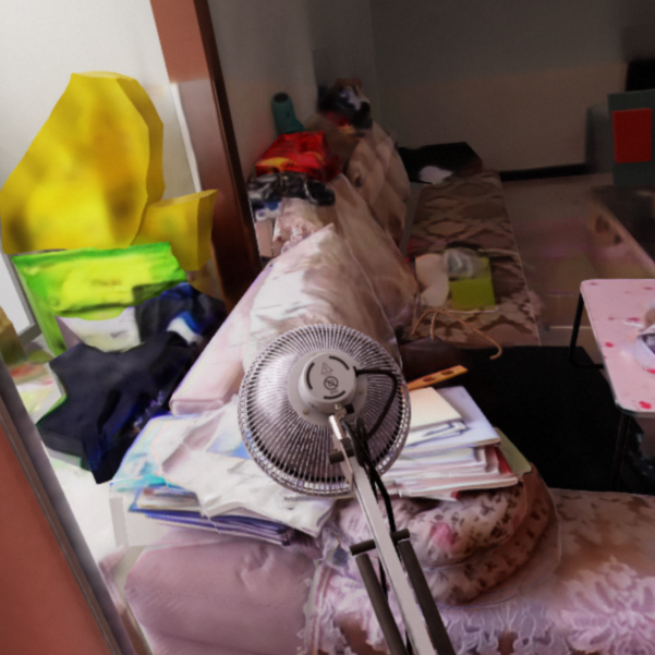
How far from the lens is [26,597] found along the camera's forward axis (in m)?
0.26

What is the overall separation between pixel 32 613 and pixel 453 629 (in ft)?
2.60

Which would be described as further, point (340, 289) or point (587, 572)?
point (340, 289)

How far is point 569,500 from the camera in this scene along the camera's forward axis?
108.0 centimetres

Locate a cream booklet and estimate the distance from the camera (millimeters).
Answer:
(432, 413), 1050 millimeters

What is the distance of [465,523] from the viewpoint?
88.4cm

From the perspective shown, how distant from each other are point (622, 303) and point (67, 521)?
1399 millimetres

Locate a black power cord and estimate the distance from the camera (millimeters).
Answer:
(381, 486), 471 millimeters

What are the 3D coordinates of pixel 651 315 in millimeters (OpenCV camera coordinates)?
(761, -28, 1326)

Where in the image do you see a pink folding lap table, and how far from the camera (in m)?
(625, 301), 1.401 m

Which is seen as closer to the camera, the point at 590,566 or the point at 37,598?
the point at 37,598

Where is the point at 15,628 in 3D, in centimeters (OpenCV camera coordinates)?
(-13.6, 13.1, 24.7)

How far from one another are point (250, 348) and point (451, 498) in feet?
1.83

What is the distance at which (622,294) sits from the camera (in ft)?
4.70

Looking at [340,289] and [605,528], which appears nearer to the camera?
[605,528]

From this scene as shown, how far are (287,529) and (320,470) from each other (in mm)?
404

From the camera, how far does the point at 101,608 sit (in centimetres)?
33.3

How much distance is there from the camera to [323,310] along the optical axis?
51.67 inches

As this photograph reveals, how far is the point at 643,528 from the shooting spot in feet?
3.29

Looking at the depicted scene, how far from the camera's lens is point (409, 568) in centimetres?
43.8
